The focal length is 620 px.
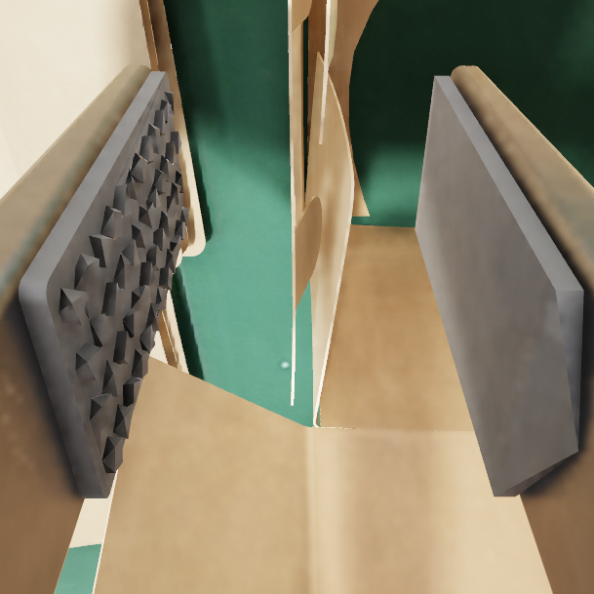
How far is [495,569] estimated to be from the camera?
11.4cm

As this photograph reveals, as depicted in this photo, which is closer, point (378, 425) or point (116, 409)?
point (116, 409)

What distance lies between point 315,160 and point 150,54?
53mm

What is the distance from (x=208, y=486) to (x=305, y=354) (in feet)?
0.437

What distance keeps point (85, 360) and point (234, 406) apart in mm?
74

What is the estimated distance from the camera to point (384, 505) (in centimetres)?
12.1

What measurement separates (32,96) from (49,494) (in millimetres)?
157

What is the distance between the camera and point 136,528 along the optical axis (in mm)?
94

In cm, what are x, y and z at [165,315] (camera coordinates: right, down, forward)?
(-4.5, 0.6, 21.3)

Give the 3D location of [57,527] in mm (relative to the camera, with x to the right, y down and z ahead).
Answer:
(-20, 19, 51)

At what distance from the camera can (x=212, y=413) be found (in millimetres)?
117

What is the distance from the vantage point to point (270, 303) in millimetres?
225

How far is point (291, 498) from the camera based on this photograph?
0.118m

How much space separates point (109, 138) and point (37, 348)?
1.05 inches

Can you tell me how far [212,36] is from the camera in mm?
175

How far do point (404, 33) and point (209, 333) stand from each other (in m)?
0.123

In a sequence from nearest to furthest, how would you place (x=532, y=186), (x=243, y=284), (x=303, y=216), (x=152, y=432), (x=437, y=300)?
(x=532, y=186)
(x=437, y=300)
(x=152, y=432)
(x=303, y=216)
(x=243, y=284)

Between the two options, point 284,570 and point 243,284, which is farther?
point 243,284

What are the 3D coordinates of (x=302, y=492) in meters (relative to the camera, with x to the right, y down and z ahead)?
(0.001, 0.038, 0.121)

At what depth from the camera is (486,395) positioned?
60mm

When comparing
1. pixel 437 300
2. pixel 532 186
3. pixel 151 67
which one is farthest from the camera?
pixel 151 67

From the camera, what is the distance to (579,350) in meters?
0.044

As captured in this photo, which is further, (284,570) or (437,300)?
(284,570)
